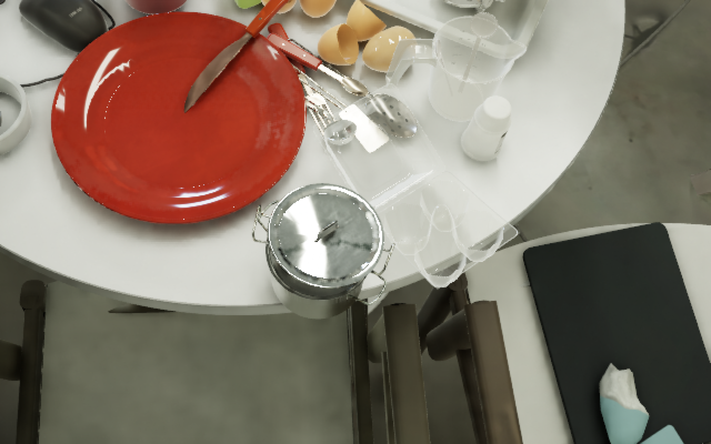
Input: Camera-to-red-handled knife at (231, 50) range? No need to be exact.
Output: 82 centimeters
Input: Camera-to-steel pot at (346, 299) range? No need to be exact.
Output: 69 centimeters
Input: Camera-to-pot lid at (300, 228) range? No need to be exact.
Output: 66 centimeters
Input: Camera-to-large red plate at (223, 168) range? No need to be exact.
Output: 78 centimeters
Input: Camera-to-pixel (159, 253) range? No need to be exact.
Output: 74 centimeters
